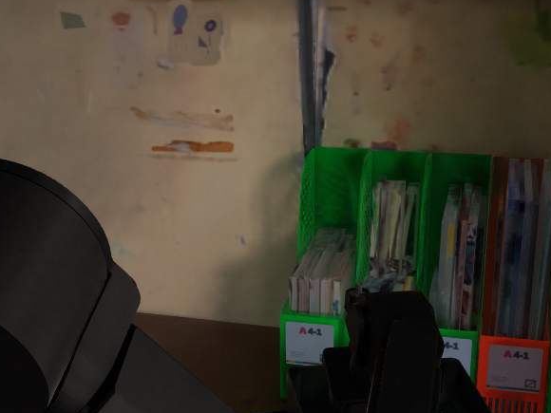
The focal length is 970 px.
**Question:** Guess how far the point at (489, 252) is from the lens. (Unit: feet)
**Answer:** 5.3

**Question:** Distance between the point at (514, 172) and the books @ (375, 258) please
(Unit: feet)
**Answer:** 0.8

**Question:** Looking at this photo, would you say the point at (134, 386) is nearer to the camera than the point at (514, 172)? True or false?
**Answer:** true

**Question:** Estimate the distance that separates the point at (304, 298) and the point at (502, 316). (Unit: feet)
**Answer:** 0.9

